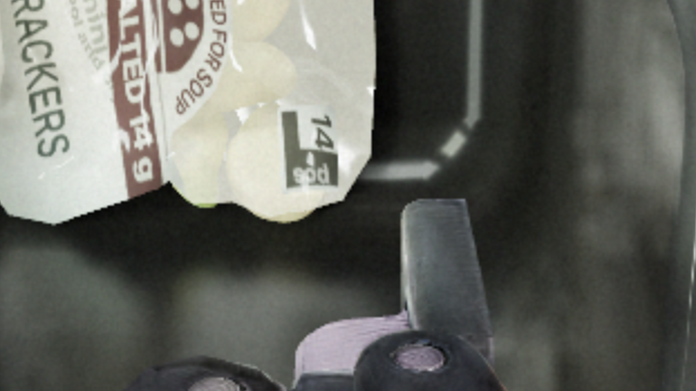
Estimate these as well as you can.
Work out whether the point at (694,235) or the point at (518,197) is the more distant one. The point at (518,197)
Of the point at (681,83) and the point at (19,188), which has the smaller depth? The point at (681,83)
Give me the range from the camera to the point at (92,182). 0.308 m
